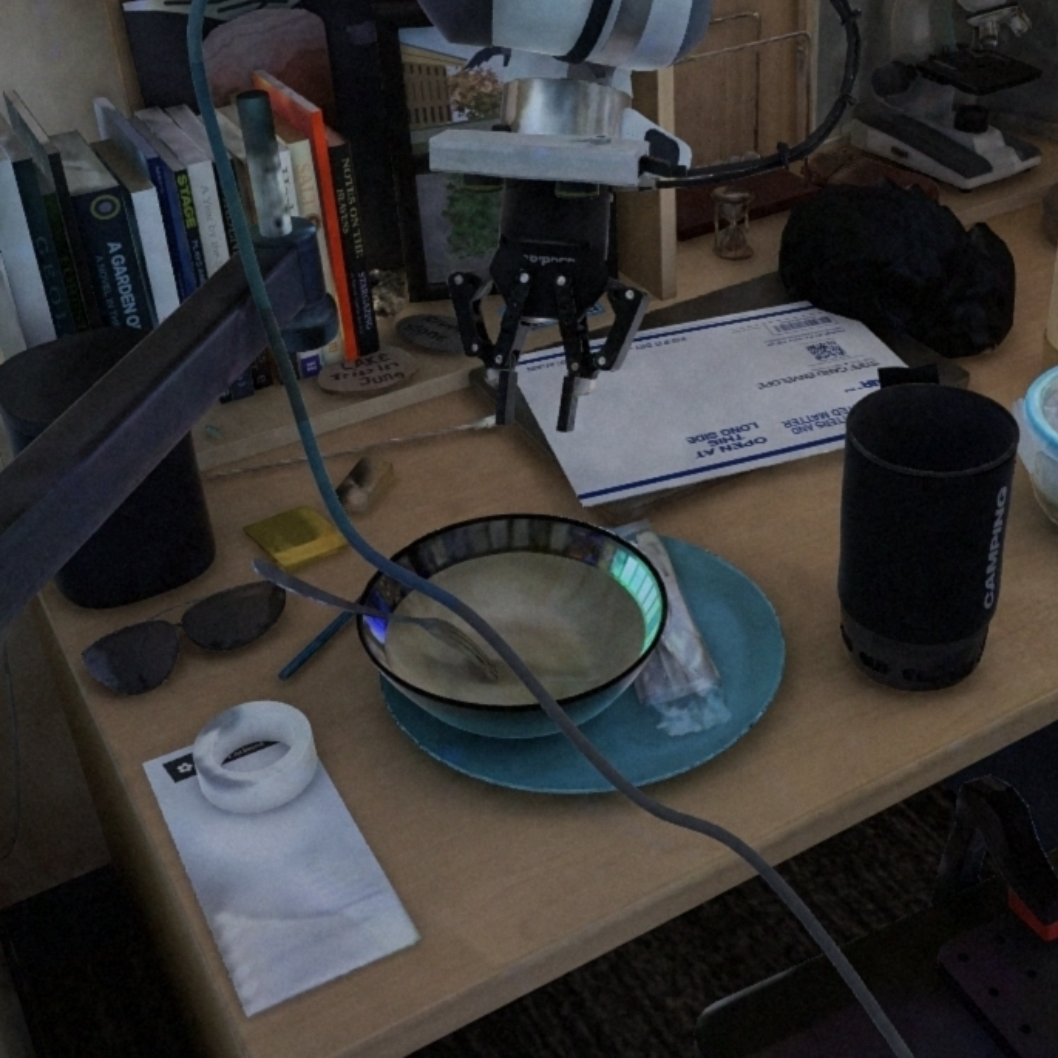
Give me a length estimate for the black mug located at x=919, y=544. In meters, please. 0.201 m.
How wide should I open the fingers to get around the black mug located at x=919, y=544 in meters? Around 0.100 m across.
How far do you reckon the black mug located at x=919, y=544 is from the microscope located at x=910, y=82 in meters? It comes to 0.881 m.
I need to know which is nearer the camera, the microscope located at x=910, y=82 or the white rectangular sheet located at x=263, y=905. That would be the white rectangular sheet.
